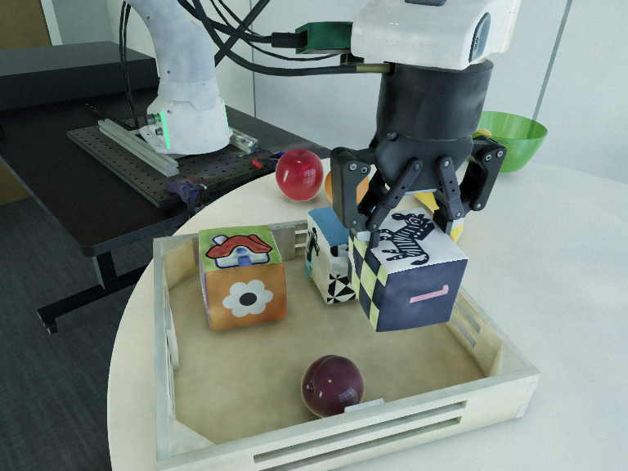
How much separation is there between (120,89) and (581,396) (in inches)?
56.78

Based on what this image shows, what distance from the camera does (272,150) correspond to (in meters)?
1.07

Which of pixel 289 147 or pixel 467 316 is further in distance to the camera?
pixel 289 147

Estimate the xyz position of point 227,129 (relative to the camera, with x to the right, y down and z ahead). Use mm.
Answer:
(-193, -236, 999)

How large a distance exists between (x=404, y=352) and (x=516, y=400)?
0.11 metres

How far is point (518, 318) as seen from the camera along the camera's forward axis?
0.50 m

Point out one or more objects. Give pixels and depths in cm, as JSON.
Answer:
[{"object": "dark plum", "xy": [332, 375], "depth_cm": 35.2}, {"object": "red apple", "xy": [302, 181], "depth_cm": 67.1}, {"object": "colorful plush cube", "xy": [230, 300], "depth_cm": 43.6}, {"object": "zebra cube", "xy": [388, 286], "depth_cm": 35.5}]

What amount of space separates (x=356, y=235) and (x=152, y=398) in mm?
230

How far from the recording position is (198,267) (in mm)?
537

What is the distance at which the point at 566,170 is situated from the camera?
85.6 cm

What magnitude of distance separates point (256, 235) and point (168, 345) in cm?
13.9

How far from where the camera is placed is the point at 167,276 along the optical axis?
498 mm

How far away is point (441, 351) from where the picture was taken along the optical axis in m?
0.45

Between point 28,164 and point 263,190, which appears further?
point 28,164

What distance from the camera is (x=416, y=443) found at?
1.193 ft

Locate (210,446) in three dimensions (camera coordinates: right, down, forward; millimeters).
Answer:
(-69, 142, 300)

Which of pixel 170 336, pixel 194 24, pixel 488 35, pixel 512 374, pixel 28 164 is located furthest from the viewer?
pixel 28 164

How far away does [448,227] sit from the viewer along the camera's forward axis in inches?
15.18
